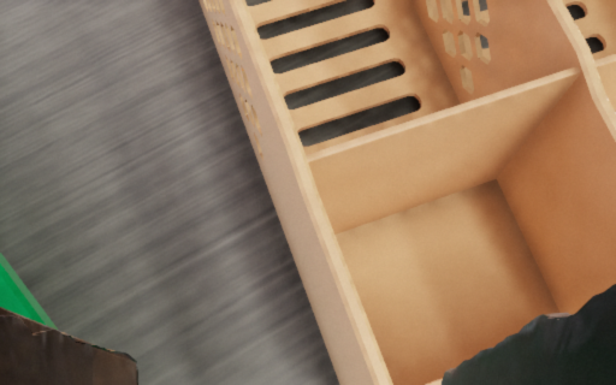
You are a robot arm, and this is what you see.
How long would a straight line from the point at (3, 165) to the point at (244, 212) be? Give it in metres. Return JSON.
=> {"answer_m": 0.093}
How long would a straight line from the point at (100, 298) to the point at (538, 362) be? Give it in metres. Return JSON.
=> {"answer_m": 0.216}
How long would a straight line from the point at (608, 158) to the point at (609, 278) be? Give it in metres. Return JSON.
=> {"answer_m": 0.040}
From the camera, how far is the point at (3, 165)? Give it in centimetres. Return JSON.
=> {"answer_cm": 26.9}
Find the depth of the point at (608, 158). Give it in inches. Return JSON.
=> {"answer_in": 7.5}
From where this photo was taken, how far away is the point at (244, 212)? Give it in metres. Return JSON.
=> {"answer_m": 0.266}
